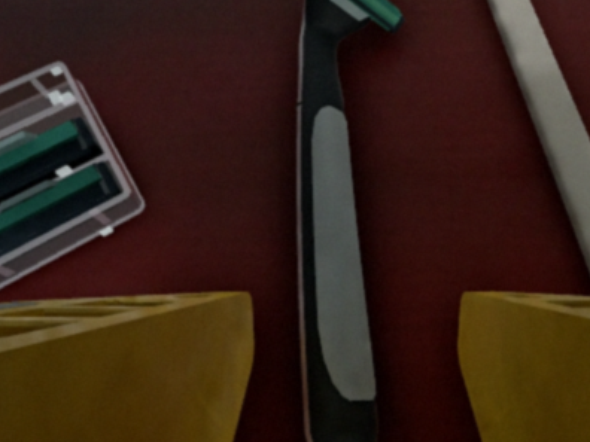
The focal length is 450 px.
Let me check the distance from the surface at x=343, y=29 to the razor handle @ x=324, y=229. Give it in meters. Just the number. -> 0.064
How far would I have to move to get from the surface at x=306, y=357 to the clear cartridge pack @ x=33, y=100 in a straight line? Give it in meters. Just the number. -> 0.108
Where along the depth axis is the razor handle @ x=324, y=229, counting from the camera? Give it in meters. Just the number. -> 0.097
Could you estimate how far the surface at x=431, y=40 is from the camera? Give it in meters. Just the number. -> 0.134
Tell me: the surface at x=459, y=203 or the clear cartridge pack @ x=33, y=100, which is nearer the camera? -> surface at x=459, y=203
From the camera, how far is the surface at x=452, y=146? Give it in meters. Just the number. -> 0.118
